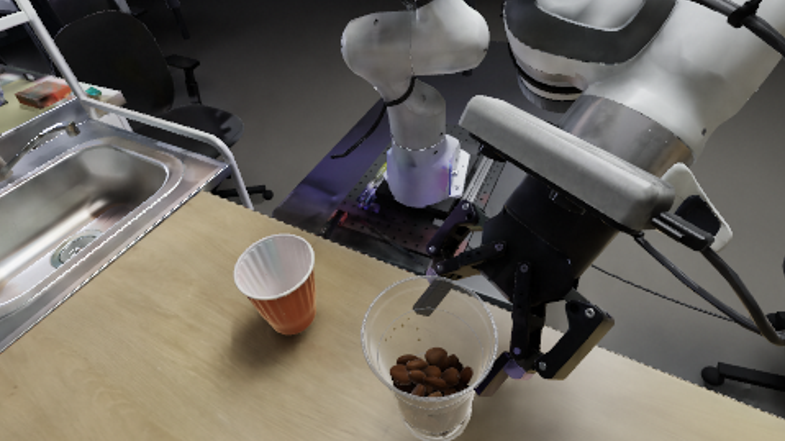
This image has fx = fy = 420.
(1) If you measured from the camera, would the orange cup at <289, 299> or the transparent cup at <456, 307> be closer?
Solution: The transparent cup
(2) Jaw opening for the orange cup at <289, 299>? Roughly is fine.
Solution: About 9 cm
